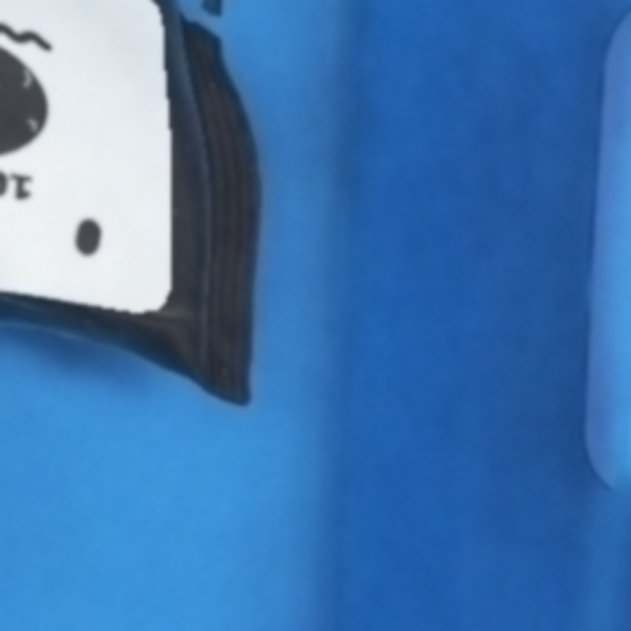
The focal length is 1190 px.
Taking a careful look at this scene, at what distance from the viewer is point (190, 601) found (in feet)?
0.788

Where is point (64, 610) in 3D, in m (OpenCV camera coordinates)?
(-0.047, 0.056, 0.228)

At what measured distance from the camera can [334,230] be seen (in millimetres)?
242

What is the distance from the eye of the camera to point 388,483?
238 millimetres

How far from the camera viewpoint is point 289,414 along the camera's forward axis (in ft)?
0.802

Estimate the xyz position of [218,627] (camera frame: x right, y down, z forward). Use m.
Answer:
(-0.019, 0.063, 0.244)

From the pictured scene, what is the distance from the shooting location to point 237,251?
0.678ft

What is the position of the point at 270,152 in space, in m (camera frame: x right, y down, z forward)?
(-0.009, -0.032, 0.233)

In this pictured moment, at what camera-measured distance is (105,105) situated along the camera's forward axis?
0.597 ft

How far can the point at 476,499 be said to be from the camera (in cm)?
21.9

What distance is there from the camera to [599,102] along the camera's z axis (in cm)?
18.6

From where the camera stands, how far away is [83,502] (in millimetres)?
226
